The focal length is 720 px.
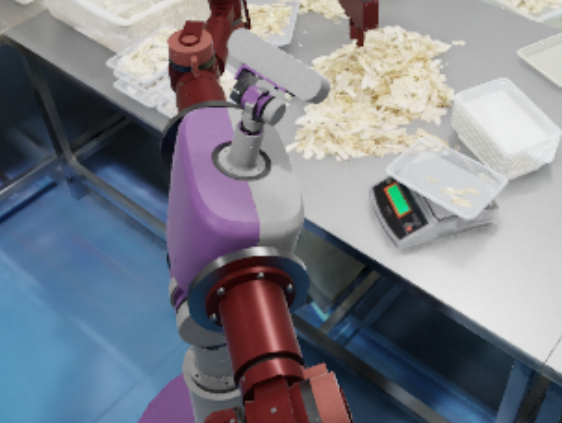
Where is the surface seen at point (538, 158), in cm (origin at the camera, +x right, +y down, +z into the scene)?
(62.1, -12.7, 167.8)

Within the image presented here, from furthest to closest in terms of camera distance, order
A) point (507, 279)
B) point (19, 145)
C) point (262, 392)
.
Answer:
point (19, 145)
point (507, 279)
point (262, 392)

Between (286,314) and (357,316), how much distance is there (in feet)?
4.714

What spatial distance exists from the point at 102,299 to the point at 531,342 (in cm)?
153.7

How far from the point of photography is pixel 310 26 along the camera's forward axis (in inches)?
87.56

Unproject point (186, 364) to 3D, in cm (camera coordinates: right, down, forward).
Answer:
(-18.5, 30.2, 146.6)

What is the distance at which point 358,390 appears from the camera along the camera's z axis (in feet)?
7.237

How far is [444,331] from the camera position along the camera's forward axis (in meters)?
2.323

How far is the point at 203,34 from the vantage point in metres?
1.354

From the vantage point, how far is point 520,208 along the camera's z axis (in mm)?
1661

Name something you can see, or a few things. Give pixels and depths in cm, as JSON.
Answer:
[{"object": "empty tray", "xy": [555, 62], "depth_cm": 203.5}, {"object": "clear plastic tray", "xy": [449, 164], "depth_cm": 165.2}]

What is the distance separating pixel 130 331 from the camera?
2.405 m

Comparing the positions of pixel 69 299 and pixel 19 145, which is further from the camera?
pixel 19 145

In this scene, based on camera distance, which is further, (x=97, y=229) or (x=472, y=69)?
(x=97, y=229)

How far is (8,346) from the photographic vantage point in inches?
94.42

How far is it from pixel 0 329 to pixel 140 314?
448 millimetres

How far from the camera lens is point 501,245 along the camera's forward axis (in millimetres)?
1591

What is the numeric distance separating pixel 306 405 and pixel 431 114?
119.1 centimetres
